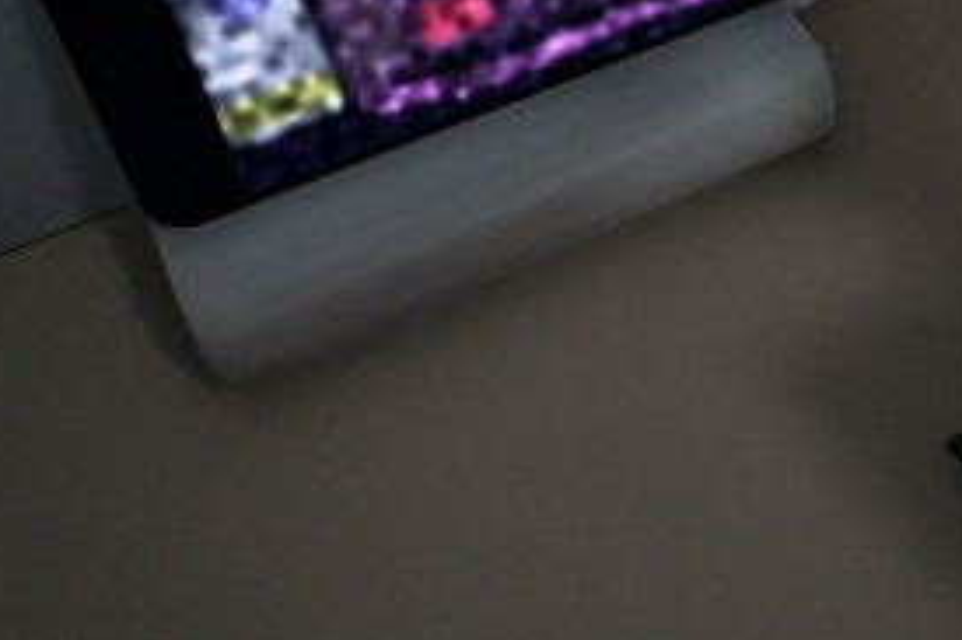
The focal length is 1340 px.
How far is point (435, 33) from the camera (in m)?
0.281
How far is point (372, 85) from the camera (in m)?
0.280
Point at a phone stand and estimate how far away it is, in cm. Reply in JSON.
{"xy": [295, 257], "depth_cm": 27.3}
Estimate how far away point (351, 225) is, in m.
0.277
